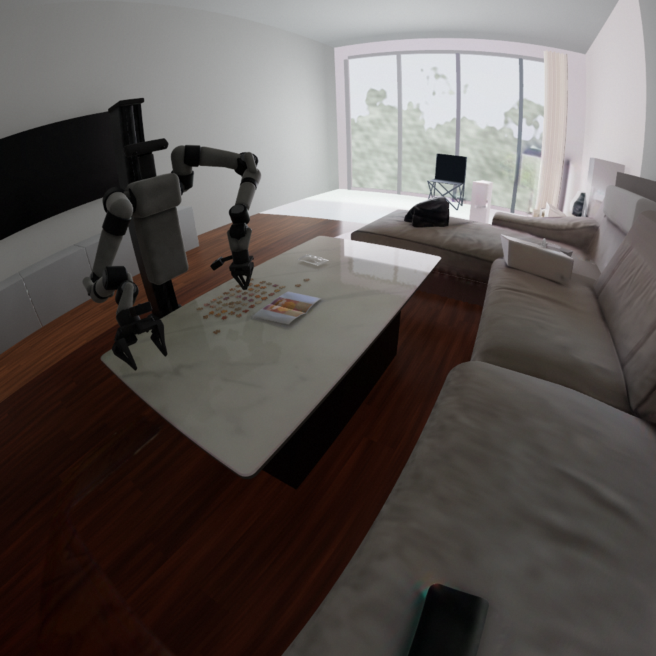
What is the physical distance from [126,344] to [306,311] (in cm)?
57.2

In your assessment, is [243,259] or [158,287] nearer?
[243,259]

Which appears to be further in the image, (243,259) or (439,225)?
(439,225)

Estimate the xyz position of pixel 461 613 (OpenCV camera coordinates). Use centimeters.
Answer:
(18.8, 40.1, 30.4)

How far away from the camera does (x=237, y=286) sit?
49.18 inches

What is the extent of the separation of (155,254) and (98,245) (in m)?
0.250

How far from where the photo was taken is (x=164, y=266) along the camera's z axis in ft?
3.718

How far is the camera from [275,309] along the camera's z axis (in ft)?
3.488

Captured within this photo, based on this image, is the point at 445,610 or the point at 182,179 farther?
the point at 182,179

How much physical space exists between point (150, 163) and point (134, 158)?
121mm

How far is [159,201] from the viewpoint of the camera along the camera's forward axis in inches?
39.32

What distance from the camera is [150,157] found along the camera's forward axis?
0.937 meters

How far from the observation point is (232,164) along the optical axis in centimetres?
111.2

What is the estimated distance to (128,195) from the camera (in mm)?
919

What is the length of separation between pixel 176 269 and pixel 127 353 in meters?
0.630

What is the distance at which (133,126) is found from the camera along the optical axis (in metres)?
0.905

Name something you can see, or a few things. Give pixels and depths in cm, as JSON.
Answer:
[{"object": "creased paper picture sheet", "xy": [295, 305], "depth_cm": 108.1}, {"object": "white box", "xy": [546, 254], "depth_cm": 123.2}, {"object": "black bag", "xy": [437, 207], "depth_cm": 200.8}]

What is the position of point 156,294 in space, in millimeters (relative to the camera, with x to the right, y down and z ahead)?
(-741, -145, 1268)
